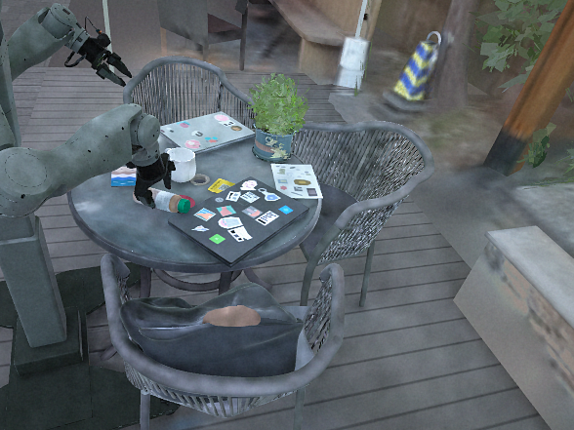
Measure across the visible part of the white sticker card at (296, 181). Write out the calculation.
Physical size ~ 15.1 cm
Opposite edges: (274, 181), (317, 181)
Apparent size = 317 - 274 = 43 px
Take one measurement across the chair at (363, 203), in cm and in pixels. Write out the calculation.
Physical size ~ 84.8 cm
Opposite edges: (363, 121), (363, 306)
Apparent size = 306 - 121 = 185 px
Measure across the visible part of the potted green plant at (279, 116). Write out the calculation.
Physical size ~ 18.0 cm
Opposite edges: (253, 119), (304, 115)
Apparent size = sqrt((304 - 253)**2 + (119 - 115)**2) = 51 px
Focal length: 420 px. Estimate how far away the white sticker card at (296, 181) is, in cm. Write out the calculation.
Distance from the camera = focal length * physical size / apparent size = 420 * 15.1 / 43 = 147.5 cm
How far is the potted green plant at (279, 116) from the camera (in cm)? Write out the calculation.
Distance from the camera = focal length * physical size / apparent size = 420 * 18.0 / 51 = 148.2 cm
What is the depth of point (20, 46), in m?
1.264
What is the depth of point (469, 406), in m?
1.664
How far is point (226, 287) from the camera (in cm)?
142.5
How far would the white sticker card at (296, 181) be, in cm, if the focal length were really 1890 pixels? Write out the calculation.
Distance from the camera = focal length * physical size / apparent size = 1890 * 15.1 / 43 = 663.7 cm
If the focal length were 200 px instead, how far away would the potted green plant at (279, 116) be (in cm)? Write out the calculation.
Distance from the camera = focal length * physical size / apparent size = 200 * 18.0 / 51 = 70.6 cm
